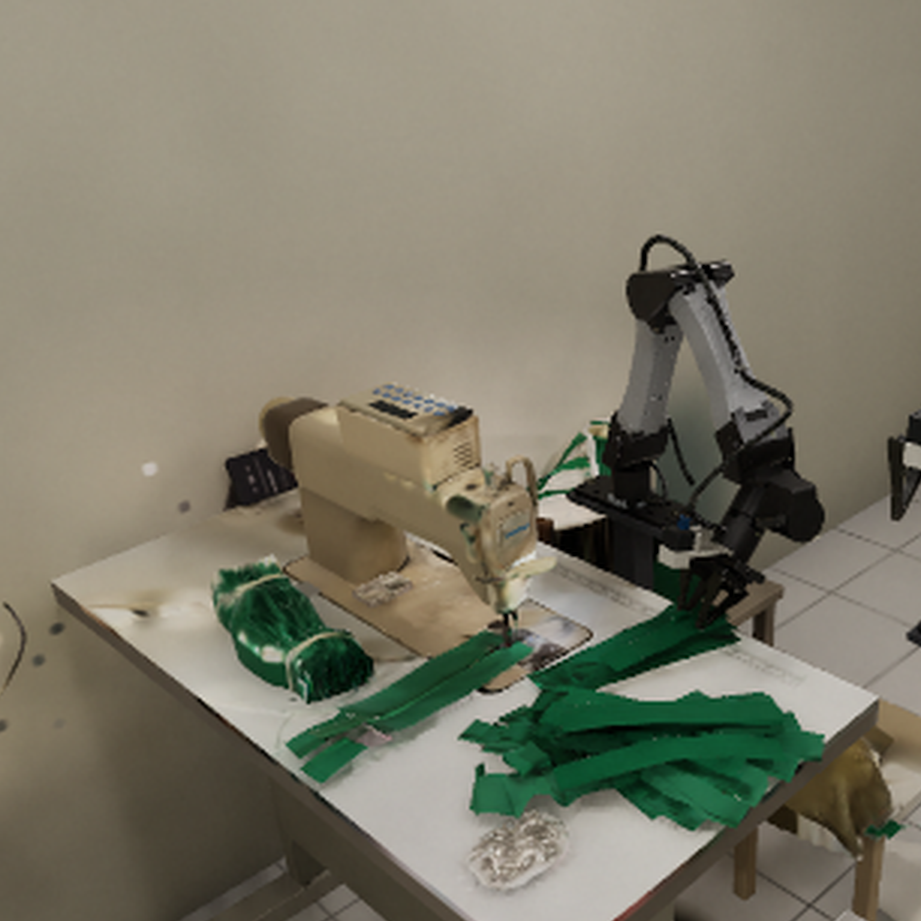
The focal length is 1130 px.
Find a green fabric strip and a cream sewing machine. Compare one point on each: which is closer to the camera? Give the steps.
Green fabric strip: at (741, 747), depth ~ 121.3 cm
Cream sewing machine: at (377, 440), depth ~ 141.2 cm
Depths: 121.3 < 141.2
Closer: green fabric strip
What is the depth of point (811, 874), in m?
2.092
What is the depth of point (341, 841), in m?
1.790
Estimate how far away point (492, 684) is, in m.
1.378
